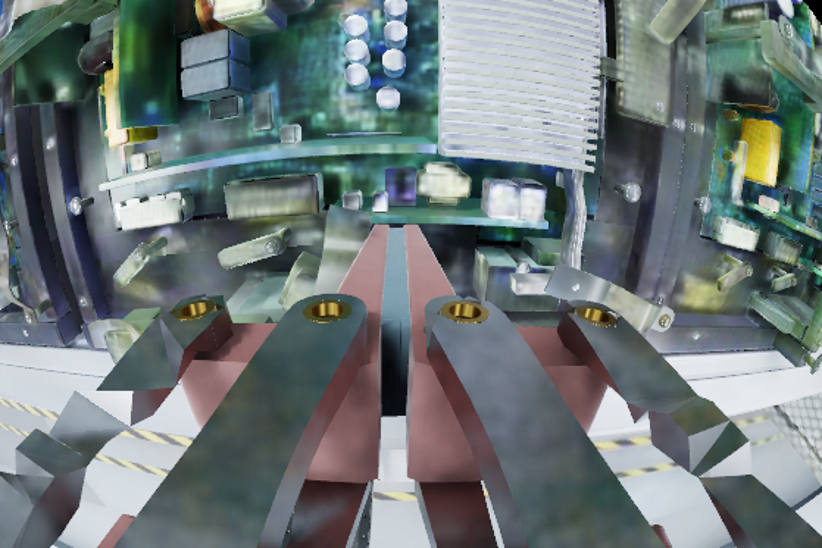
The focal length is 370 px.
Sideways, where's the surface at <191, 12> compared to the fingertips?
Left 81 millimetres
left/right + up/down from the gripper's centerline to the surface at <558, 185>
Right 66 millimetres and up 22 millimetres
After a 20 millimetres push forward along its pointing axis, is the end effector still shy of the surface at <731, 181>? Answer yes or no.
Yes
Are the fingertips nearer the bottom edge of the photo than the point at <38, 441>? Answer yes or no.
No
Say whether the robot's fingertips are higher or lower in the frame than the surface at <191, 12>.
Lower
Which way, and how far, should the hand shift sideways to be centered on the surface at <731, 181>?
Right 176 millimetres
